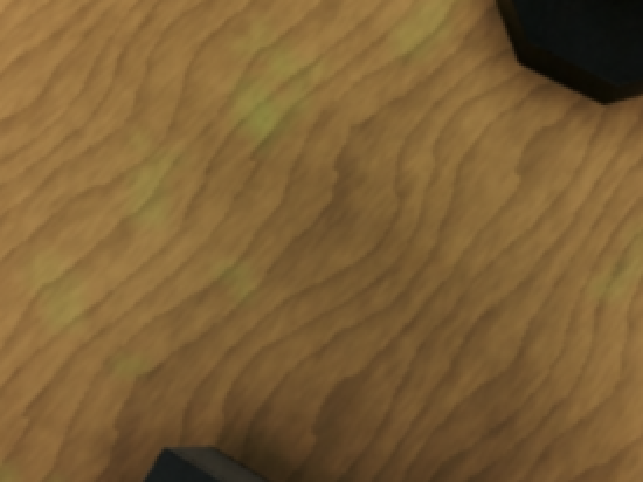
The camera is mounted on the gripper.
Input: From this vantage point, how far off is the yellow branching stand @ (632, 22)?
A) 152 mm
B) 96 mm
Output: A
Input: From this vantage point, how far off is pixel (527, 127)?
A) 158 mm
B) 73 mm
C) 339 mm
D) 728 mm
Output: A
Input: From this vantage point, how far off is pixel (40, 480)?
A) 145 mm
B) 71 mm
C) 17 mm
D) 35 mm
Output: A
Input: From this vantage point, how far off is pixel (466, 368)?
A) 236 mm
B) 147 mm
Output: B
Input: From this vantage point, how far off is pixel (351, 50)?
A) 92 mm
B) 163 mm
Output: B
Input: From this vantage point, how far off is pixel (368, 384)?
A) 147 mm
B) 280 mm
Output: A
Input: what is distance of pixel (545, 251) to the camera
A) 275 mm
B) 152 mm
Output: B
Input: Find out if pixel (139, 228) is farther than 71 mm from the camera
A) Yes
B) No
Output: A
